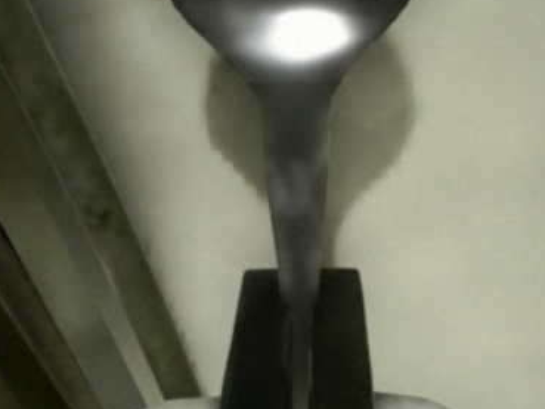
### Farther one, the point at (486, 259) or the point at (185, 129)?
the point at (486, 259)

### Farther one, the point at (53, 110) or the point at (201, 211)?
the point at (201, 211)

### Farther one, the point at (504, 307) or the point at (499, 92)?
the point at (504, 307)

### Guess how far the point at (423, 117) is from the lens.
125 millimetres

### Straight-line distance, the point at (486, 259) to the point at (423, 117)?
32 millimetres

